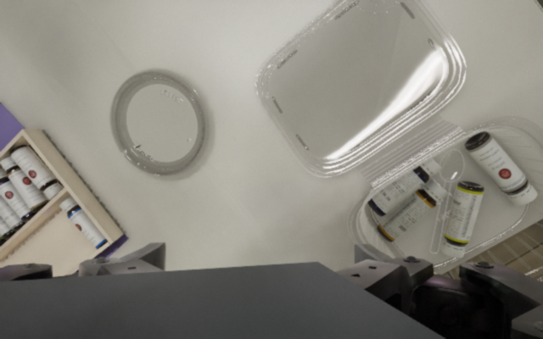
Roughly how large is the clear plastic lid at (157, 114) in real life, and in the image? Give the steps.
True size ≈ 13.5 cm
Edge pixels: (157, 65), (157, 180)
Size in pixels = 180 − 65 = 115 px
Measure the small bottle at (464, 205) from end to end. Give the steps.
True size ≈ 6.6 cm
Edge pixels: (454, 244), (471, 182)
Size in pixels = √((471 − 454)² + (244 − 182)²) = 64 px
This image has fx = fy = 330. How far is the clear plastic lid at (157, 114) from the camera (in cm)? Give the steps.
Depth = focal length × true size ÷ size in pixels = 330 × 13.5 ÷ 115 = 38.7 cm
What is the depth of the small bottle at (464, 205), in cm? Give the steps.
Depth = focal length × true size ÷ size in pixels = 330 × 6.6 ÷ 64 = 34.0 cm
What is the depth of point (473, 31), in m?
0.308
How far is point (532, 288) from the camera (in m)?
0.079
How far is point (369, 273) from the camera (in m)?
0.078
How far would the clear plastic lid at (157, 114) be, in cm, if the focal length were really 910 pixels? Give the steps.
Depth = focal length × true size ÷ size in pixels = 910 × 13.5 ÷ 115 = 106.8 cm
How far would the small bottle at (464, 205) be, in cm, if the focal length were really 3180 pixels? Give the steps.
Depth = focal length × true size ÷ size in pixels = 3180 × 6.6 ÷ 64 = 327.9 cm
